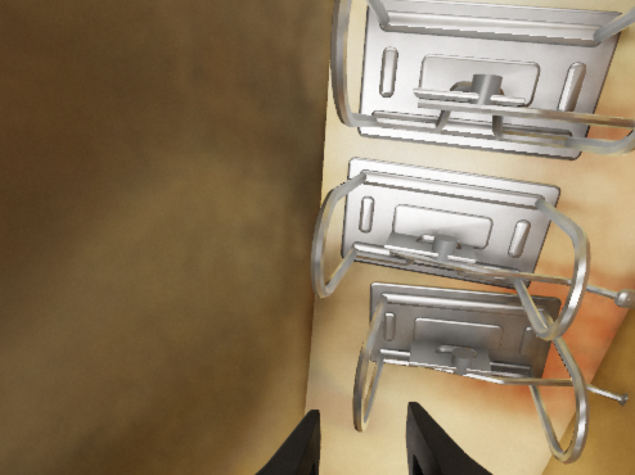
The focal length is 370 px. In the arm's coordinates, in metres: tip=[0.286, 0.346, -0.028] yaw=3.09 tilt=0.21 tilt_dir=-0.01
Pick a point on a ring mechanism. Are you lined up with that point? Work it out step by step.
Ring mechanism: at (406, 311)
Where the gripper would land: (389, 324)
Gap right in the picture ~ 0.008 m
Gap up in the picture ~ 0.007 m
Picture right, in the arm's axes = (cos(yaw), sin(yaw)) = (cos(3.09), sin(3.09)) = (-0.999, 0.052)
Picture up, in the arm's axes = (-sin(yaw), cos(yaw)) = (-0.052, -0.999)
Move = gap right * picture right + gap up * picture up = 0.008 * (-0.999, 0.052) + 0.007 * (-0.052, -0.999) = (-0.008, -0.007) m
Target = tip + move = (0.286, 0.346) + (-0.008, -0.007) = (0.278, 0.339) m
Distance to move = sqrt((-0.008)**2 + (-0.007)**2) = 0.011 m
Lined up (within 0.02 m)? 0.011 < 0.02, so yes
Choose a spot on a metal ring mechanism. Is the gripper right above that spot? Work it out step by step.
Metal ring mechanism: at (539, 60)
Where the gripper would land: (389, 324)
Gap right in the picture ~ 0.045 m
Gap up in the picture ~ 0.104 m
Picture right, in the arm's axes = (cos(yaw), sin(yaw)) = (cos(3.09), sin(3.09)) = (-0.999, 0.052)
Picture up, in the arm's axes = (-sin(yaw), cos(yaw)) = (-0.052, -0.999)
Move = gap right * picture right + gap up * picture up = 0.045 * (-0.999, 0.052) + 0.104 * (-0.052, -0.999) = (-0.050, -0.102) m
Target = tip + move = (0.286, 0.346) + (-0.050, -0.102) = (0.236, 0.244) m
Distance to move = sqrt((-0.050)**2 + (-0.102)**2) = 0.114 m
Lined up (within 0.02 m)? 0.114 >= 0.02, so no
